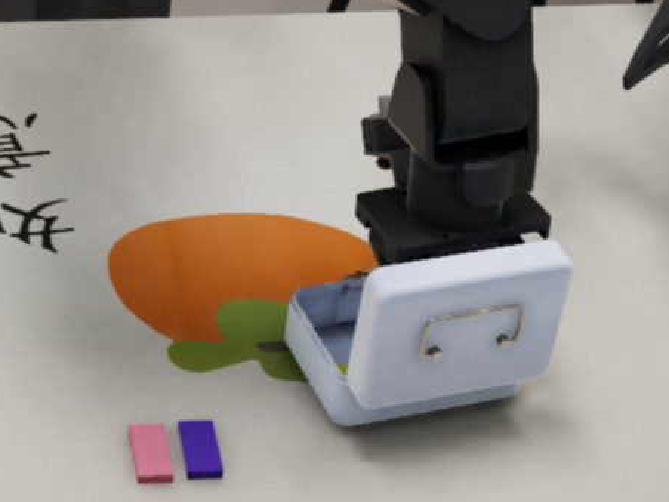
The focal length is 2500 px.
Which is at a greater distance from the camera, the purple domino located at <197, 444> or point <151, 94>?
point <151, 94>
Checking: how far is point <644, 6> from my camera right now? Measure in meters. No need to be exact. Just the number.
1.9
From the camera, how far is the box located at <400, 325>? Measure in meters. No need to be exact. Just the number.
1.4
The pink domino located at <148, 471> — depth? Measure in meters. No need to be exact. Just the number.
1.4
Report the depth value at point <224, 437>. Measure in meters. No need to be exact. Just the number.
1.5
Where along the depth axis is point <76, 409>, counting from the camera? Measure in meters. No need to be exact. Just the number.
1.5
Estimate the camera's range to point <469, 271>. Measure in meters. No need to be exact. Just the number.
1.4
